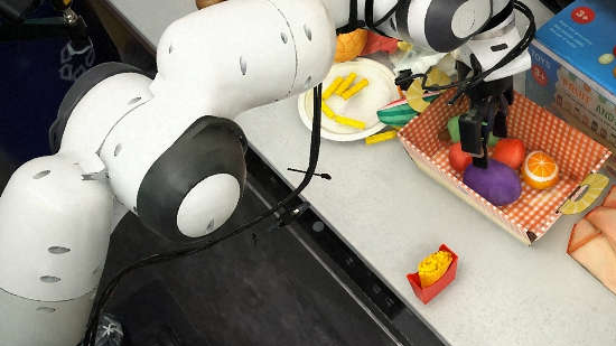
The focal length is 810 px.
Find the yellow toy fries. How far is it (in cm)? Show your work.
Position in the image: (441, 259)
Opposite edges: (420, 278), (450, 252)
Size in pixels = √((450 - 420)² + (278 - 252)²) = 40 px
Real size ≈ 5.5 cm
Depth = focal length · real size / size in pixels = 810 · 5.5 / 40 = 111.4 cm
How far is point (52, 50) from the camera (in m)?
2.222
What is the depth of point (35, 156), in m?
2.486
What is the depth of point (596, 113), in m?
1.172
